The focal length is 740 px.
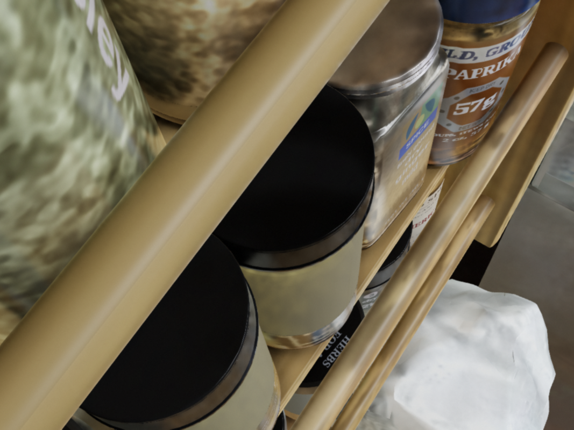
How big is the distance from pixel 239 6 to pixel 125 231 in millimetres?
41

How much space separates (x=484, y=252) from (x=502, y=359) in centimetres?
125.4

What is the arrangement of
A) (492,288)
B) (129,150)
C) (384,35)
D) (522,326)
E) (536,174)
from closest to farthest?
1. (129,150)
2. (384,35)
3. (522,326)
4. (536,174)
5. (492,288)

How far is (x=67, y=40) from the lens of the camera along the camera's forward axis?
7.0 centimetres

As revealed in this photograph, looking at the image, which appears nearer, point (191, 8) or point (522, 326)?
point (191, 8)

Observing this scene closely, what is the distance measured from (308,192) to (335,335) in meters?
0.129

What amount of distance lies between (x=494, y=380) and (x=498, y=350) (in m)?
0.018

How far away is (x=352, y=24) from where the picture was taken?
84 millimetres

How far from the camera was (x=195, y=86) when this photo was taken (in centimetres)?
11.4

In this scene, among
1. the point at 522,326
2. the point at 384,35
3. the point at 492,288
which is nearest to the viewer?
the point at 384,35

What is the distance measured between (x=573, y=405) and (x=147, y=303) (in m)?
1.148

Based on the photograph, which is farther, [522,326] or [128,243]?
[522,326]

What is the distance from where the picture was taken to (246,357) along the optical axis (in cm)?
17.2

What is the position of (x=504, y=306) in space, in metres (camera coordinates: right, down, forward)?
(0.123, 0.052, 0.419)

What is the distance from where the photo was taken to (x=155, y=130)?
0.102 metres

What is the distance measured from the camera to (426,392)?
1.253 feet

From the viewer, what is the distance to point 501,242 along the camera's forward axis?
0.822m

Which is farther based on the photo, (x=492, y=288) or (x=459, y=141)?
(x=492, y=288)

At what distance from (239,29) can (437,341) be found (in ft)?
1.045

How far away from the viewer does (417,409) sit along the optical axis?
1.239 feet

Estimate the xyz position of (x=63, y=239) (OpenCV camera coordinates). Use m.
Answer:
(-0.026, 0.003, 0.085)

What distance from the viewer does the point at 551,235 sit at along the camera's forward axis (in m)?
0.746

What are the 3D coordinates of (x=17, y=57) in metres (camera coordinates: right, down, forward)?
(-0.023, -0.014, 0.064)
